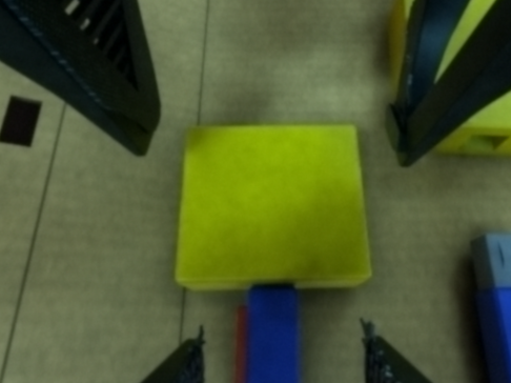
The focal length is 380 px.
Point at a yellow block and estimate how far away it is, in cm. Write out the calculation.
Pixel: (290, 192)
Opposite edges: (181, 208), (363, 205)
Size in the image = √((363 - 181)² + (208 - 205)²) = 182 px
Real size ≈ 6.1 cm
Depth = focal length · real size / size in the image = 380 · 6.1 / 182 = 12.7 cm
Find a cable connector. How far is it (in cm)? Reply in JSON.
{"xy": [508, 324], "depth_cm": 12.0}
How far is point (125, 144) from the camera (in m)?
0.103
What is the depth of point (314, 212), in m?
0.127
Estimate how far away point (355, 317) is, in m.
0.138
